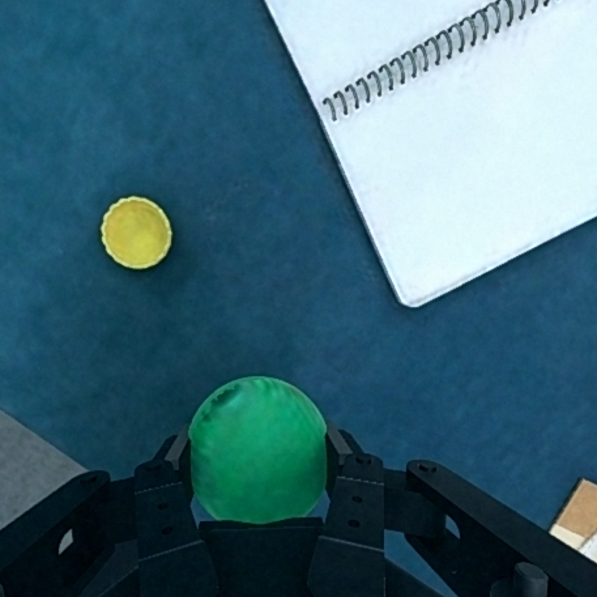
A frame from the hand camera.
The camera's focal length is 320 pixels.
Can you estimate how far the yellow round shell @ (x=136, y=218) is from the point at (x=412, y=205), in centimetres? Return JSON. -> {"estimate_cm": 19.8}
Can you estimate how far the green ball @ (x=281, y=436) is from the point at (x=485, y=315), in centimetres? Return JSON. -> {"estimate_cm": 21.5}
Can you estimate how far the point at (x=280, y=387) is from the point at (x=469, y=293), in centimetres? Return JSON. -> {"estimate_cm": 19.4}
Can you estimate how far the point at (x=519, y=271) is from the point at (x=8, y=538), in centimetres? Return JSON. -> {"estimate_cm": 31.7}
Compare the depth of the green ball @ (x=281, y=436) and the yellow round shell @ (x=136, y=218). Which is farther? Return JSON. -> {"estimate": "yellow round shell"}
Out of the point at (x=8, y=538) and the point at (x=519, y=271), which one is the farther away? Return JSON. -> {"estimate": "point at (x=519, y=271)"}
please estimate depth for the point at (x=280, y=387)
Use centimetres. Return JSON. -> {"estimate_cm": 12.8}
